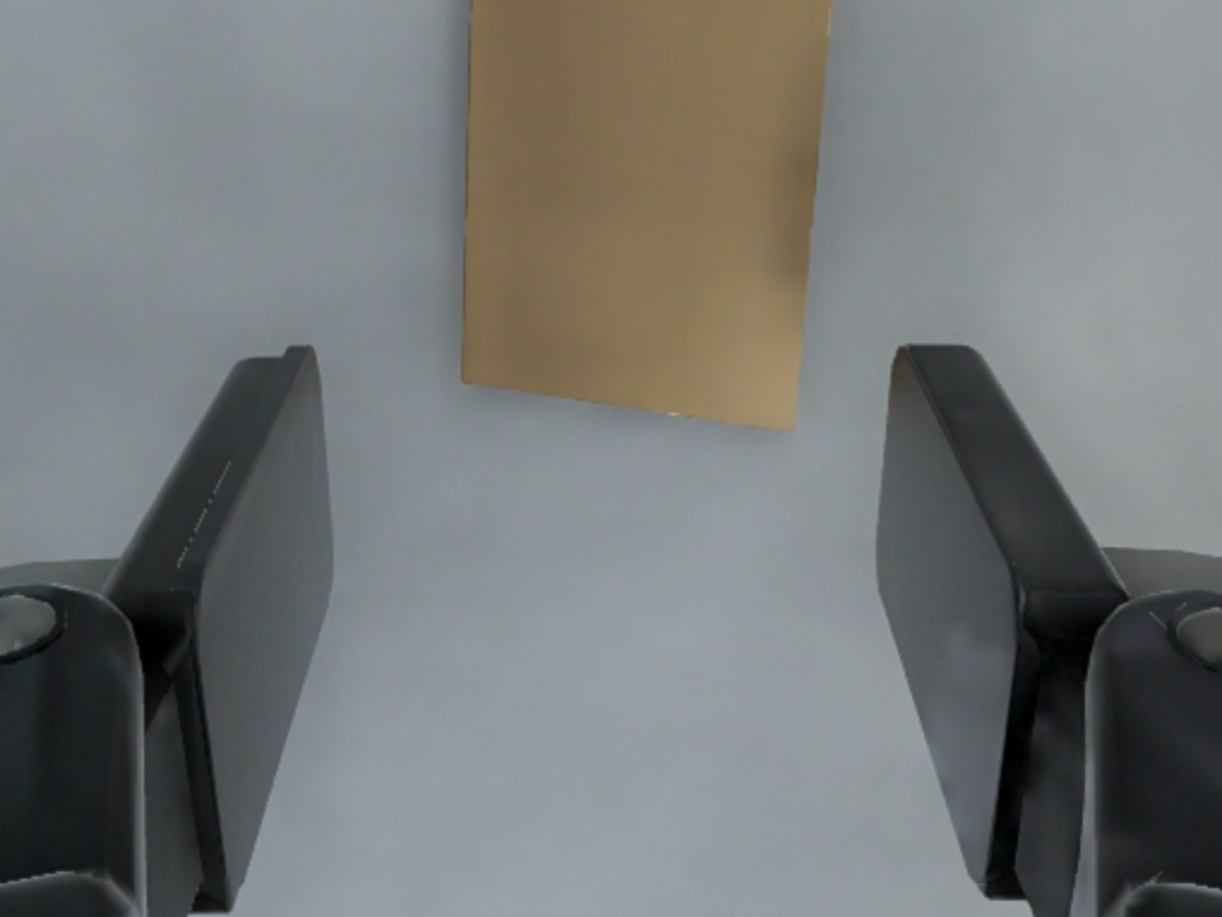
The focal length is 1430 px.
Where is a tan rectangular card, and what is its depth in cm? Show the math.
Position in the image: (618, 49)
Edge pixels: (465, 135), (818, 166)
Apparent size = √((818 − 465)² + (166 − 135)²) = 354 px
True size ≈ 3.2 cm
Distance = focal length × true size / apparent size = 1430 × 3.2 / 354 = 12.9 cm
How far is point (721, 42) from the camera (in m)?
0.13
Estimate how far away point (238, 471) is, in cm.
8.8
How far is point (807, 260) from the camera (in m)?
0.14
